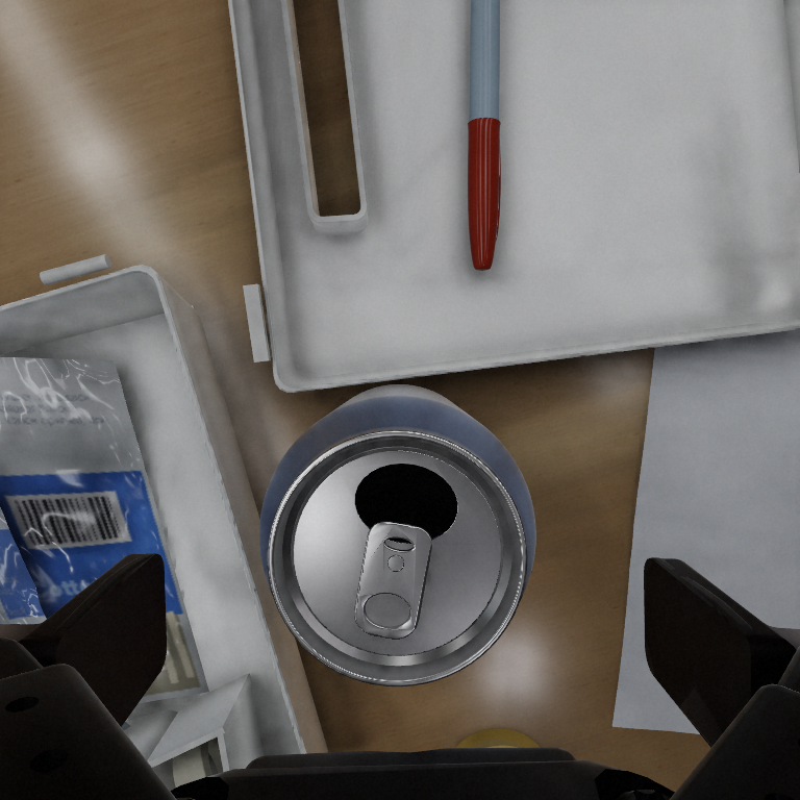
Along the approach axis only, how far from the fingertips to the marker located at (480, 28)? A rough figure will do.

11 cm

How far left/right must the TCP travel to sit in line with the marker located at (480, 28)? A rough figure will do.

3 cm right

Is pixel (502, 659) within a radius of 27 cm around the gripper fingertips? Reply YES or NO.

YES

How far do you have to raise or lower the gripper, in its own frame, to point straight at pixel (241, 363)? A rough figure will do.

5 cm up

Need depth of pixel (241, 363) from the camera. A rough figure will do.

25 cm

